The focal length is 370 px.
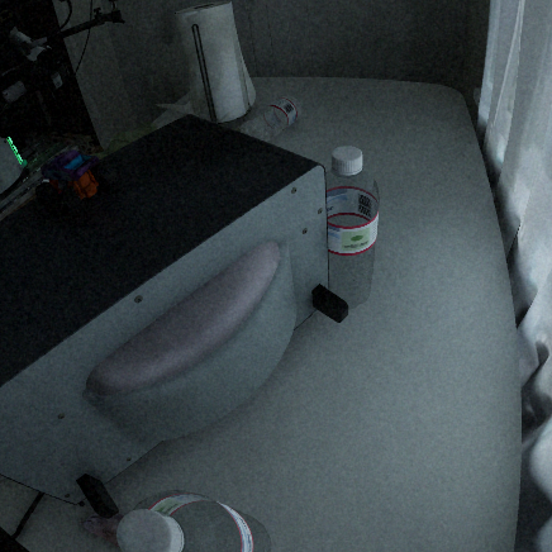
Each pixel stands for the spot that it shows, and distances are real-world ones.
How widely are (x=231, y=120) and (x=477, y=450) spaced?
776 mm

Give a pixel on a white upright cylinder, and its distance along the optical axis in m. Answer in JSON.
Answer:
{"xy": [220, 71], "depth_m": 0.704}

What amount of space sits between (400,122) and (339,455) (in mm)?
682

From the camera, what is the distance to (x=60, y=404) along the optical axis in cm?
21.8

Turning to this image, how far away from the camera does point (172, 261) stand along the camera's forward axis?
232mm

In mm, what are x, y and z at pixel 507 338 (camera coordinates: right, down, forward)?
(267, 81, 376)

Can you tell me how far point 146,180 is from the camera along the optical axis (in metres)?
0.304

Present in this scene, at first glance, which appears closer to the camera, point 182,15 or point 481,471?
point 481,471

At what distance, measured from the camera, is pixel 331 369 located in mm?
391

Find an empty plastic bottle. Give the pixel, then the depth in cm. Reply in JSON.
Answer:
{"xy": [270, 118], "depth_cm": 72.2}

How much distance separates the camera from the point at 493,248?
467 millimetres

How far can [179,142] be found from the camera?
34.5 centimetres

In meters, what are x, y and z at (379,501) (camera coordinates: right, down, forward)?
(0.091, 0.209, 0.291)

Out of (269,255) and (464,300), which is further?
(464,300)

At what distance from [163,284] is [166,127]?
0.224 meters

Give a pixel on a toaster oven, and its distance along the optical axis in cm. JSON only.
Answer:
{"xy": [191, 236], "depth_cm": 24.6}

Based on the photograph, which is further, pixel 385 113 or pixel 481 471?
pixel 385 113

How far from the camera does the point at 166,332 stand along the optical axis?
24.4cm

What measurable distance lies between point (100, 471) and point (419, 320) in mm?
371

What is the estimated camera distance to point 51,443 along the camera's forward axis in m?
0.228
